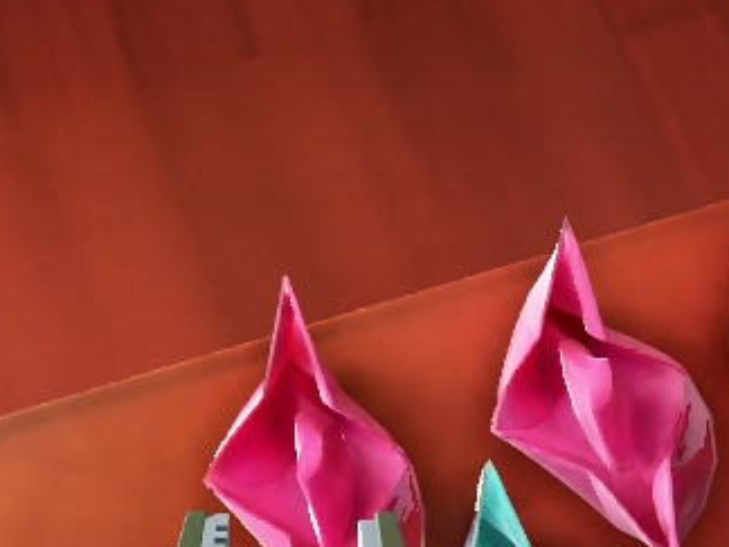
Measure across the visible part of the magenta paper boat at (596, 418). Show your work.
Actual size ≈ 3.8 cm
Endpoints: (540, 463), (672, 360)
Size in the image = √((672 − 540)² + (463 − 360)²) = 167 px
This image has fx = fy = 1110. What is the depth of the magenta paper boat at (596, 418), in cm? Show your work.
Depth = focal length × actual size / size in the image = 1110 × 3.8 / 167 = 25.3 cm
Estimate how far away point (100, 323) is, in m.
1.022
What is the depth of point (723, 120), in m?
1.129
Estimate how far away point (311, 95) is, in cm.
110.7
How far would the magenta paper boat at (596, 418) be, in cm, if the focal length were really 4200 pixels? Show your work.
Depth = focal length × actual size / size in the image = 4200 × 3.8 / 167 = 95.6 cm
